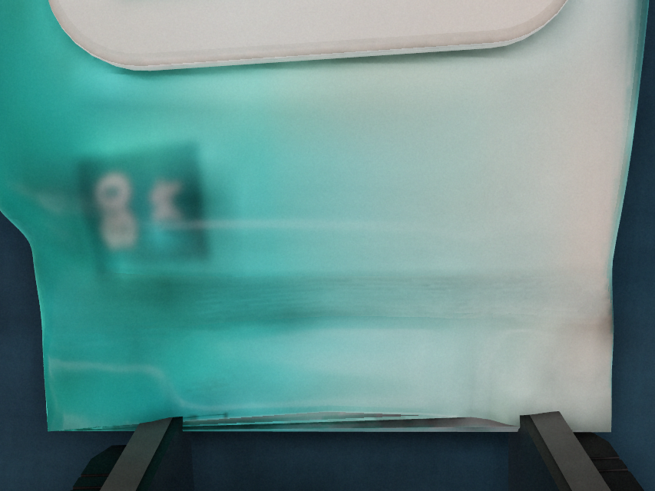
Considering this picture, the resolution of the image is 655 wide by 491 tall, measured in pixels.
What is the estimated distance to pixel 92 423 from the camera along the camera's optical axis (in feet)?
0.48

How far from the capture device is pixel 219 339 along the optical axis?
5.51 inches

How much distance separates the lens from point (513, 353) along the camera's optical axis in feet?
0.46

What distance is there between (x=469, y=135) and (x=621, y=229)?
0.07m

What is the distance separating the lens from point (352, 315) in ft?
0.46

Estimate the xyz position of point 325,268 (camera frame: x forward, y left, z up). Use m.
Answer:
(0.126, 0.000, -0.003)

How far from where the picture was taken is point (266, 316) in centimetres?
13.8

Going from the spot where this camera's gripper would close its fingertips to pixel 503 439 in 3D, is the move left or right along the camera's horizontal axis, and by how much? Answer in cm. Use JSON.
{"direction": "right", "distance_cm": 3.0}

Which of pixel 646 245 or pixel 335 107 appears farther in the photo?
pixel 646 245

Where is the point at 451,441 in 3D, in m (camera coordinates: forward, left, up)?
(0.172, -0.024, -0.038)

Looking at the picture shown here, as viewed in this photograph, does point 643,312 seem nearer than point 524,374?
No

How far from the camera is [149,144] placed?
12.0 cm

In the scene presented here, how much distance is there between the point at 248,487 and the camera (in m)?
0.17

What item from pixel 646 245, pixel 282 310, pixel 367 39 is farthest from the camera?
pixel 646 245

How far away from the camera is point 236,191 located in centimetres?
12.0

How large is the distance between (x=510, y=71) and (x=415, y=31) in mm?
15

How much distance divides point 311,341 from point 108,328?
32 mm

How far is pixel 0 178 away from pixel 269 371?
0.164 ft

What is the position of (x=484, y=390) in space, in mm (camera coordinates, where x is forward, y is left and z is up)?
(144, -25, -23)

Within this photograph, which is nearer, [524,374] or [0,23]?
[0,23]

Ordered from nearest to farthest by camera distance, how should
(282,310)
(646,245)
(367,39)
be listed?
(367,39) < (282,310) < (646,245)

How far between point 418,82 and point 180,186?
0.114ft

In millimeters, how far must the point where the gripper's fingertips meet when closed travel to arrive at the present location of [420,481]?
28

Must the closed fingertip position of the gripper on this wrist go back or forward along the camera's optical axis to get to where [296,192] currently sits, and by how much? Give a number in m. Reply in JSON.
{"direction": "back", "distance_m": 0.030}

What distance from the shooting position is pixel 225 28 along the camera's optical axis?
4.43 inches

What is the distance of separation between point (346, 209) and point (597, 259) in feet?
0.12

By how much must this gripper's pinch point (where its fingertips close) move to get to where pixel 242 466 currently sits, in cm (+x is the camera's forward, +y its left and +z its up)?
(2.3, 2.0, -0.5)
